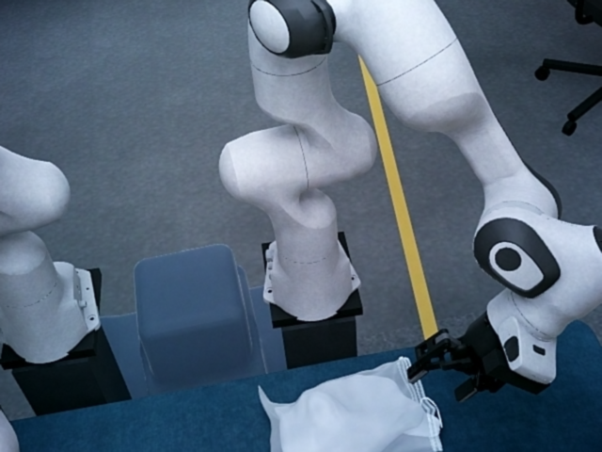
- Of the two, the surface at 138,428 and the surface at 489,220, which one is farther back?
- It would be the surface at 138,428.
- Which of these two is further from the camera: the surface at 554,277, the surface at 84,284?
- That would be the surface at 84,284.
- Figure out whether the surface at 87,411 or the surface at 509,292 is nearer the camera.
- That's the surface at 509,292.
- How far into the scene is the surface at 62,372, counting from the camera?
- Estimated at 1.43 m.
- Length of the straight line joining the surface at 489,220 and the surface at 138,428?
- The distance is about 0.71 m.
- Length of the straight line joining the surface at 84,284 and the surface at 554,277?
- About 0.94 m.
